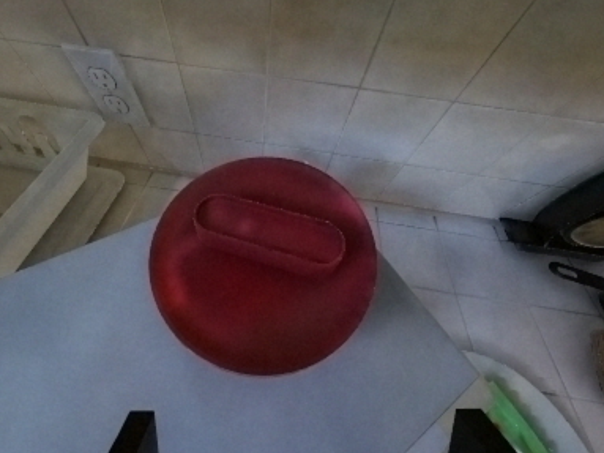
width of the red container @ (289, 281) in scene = 11.6 cm
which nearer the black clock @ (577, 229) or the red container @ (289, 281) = The red container
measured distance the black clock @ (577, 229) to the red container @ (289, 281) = 51.1 cm
